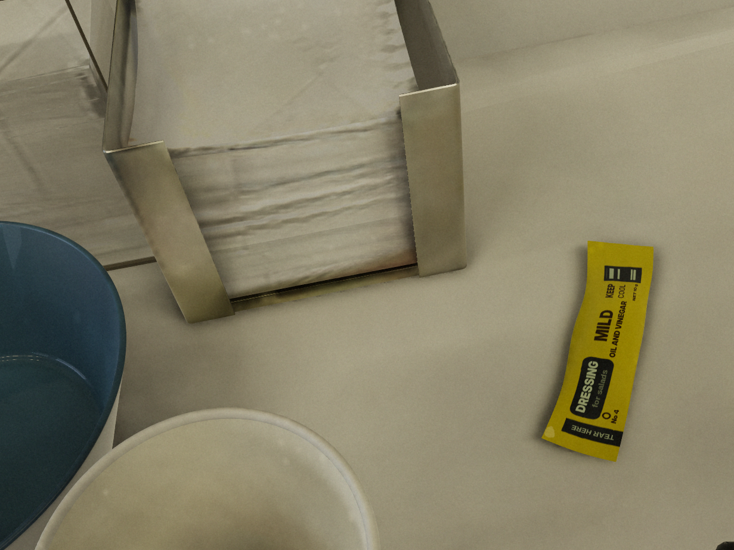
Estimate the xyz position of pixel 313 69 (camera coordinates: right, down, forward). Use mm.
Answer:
(-24, -92, 363)

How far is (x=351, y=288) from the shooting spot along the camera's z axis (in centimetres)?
39.2

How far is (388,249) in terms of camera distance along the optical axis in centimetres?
38.0

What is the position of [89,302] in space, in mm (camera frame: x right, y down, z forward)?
(-118, 12, 346)

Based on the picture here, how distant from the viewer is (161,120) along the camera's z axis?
1.165 feet

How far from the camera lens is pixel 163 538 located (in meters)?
0.247

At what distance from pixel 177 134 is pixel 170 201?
0.033 m

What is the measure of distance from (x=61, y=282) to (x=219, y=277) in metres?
0.068

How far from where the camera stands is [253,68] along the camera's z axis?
0.372 metres

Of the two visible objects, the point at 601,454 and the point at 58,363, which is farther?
the point at 58,363

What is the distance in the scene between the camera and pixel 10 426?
0.362m

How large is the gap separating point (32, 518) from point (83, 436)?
94mm

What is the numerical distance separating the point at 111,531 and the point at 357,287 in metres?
0.190

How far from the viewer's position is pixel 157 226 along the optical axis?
1.113 ft

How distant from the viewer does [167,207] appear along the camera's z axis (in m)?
0.332

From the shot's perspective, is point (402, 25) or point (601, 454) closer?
point (601, 454)

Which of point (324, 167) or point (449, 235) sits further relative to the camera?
point (449, 235)
